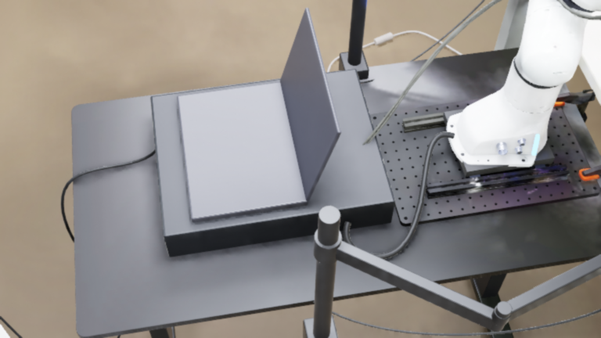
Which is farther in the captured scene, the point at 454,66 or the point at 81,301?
the point at 454,66

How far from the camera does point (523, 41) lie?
148.4cm

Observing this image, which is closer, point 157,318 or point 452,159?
point 157,318

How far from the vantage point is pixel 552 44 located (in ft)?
4.703

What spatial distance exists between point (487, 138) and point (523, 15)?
71.8 centimetres

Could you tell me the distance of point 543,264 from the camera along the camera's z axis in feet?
5.464

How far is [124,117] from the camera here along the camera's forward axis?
1.886 metres

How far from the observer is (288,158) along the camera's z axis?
1.686 meters

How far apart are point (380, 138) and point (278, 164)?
287 mm

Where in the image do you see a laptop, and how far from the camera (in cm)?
[226, 156], 169.0 cm

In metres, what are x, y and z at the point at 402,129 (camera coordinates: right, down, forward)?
(0.237, -0.092, 1.851)

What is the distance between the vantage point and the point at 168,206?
1.638 m

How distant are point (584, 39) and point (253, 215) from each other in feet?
3.121

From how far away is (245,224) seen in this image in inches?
63.68

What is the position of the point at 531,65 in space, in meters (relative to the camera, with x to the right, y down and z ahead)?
(0.422, -0.189, 1.454)

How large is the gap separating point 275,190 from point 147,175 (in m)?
0.330

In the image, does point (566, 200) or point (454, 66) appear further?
point (454, 66)

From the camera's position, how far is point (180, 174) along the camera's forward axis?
1685 millimetres
